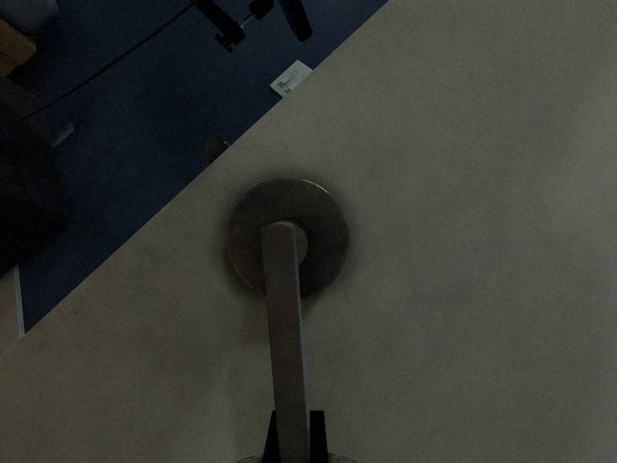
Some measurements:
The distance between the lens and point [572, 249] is 17.6 centimetres.
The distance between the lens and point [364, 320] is 17.9 centimetres.
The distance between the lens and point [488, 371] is 18.2 centimetres.
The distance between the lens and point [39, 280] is 96.9 centimetres.
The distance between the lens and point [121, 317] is 17.7 centimetres.
